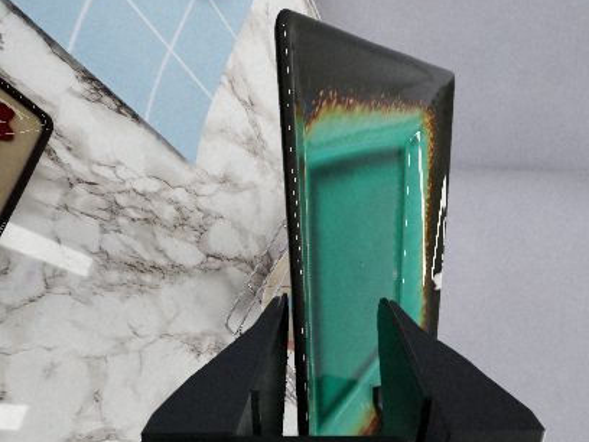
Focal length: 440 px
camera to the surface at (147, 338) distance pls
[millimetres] ~471mm
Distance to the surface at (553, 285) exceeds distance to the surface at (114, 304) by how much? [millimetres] ~338mm
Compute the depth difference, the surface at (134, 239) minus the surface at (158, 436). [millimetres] ~359mm
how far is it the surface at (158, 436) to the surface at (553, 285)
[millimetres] ~850mm
